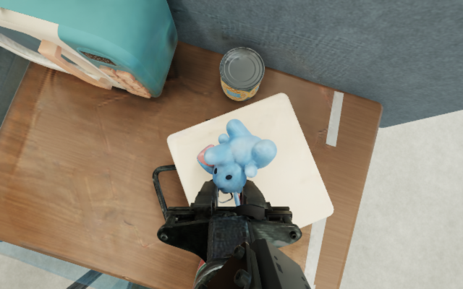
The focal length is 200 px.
For a student exercise: find the displacement, in the gripper frame, from the fingertips to the tin can at pixel (237, 72). In cm, please. Round it. 1 cm to the right / 10 cm up / 13 cm forward
Camera distance of the drawer at pixel (172, 167)? In cm, please. Round it. approximately 28 cm
Test item: indicate whether the drawer at pixel (172, 167) is located left or right of the gripper. left
